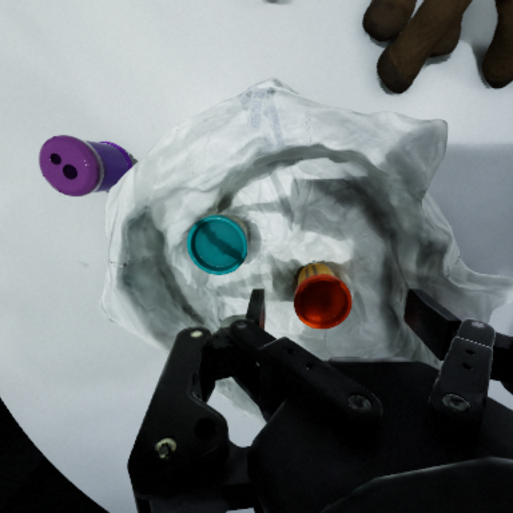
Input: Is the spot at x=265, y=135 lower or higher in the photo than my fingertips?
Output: In the photo, the spot at x=265, y=135 appears higher than the fingertips.
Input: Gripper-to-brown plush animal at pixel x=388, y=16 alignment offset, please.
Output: Slide 46 millimetres to the right and 184 millimetres up.
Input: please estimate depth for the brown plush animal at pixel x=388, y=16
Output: Roughly 196 millimetres from the viewpoint.
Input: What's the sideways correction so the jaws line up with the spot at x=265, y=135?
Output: Should be 43 millimetres to the left.
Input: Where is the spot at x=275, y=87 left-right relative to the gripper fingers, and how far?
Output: About 37 millimetres to the left.
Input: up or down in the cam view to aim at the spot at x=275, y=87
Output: The gripper should go up.
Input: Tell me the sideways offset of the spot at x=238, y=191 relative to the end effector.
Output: Close to 72 millimetres to the left.
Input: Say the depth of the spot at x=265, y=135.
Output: Roughly 170 millimetres from the viewpoint.
